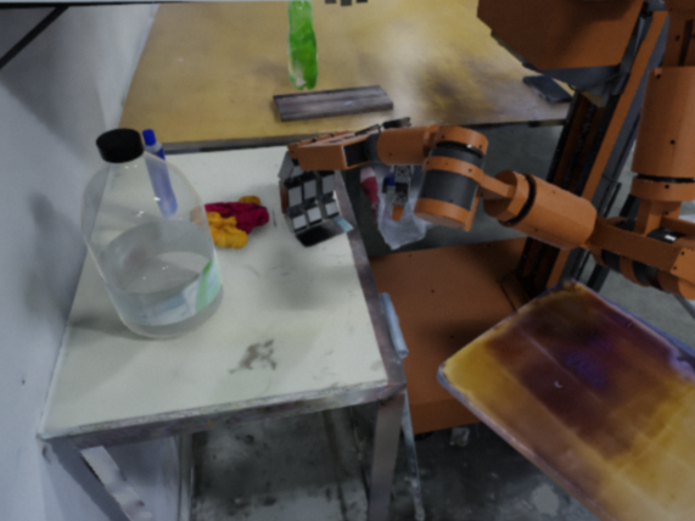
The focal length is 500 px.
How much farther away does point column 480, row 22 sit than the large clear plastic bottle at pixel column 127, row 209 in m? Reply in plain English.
Relative to the large clear plastic bottle at pixel column 127, row 209, point column 480, row 22 is further back by 1.17 m.
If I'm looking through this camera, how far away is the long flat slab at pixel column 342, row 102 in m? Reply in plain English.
The long flat slab at pixel column 342, row 102 lies at roughly 1.26 m from the camera.
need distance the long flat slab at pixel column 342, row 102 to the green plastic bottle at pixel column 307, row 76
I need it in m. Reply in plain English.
As the crow flies, the long flat slab at pixel column 342, row 102 to the green plastic bottle at pixel column 307, row 76 is 0.14 m.
